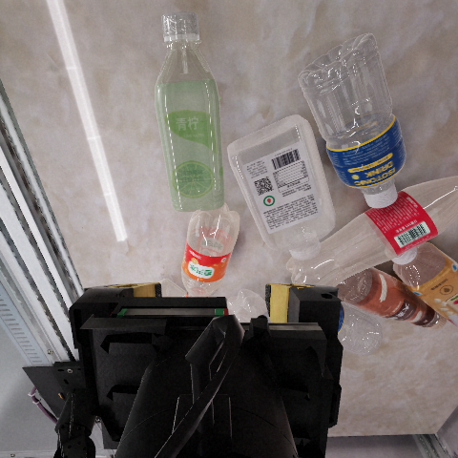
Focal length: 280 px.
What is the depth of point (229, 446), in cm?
6.3
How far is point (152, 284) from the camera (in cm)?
18.5
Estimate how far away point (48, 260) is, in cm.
38.7
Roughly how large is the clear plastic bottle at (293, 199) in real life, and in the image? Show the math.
Physical span: about 15.0 cm
Endpoints: (262, 127), (315, 248)
Apparent span = sqrt((315 - 262)^2 + (248 - 127)^2) = 132 px
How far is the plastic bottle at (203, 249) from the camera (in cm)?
32.8
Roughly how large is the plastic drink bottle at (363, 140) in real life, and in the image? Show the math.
Physical span: about 14.8 cm
Endpoints: (333, 48), (382, 196)
Apparent span = sqrt((382 - 333)^2 + (196 - 48)^2) = 156 px
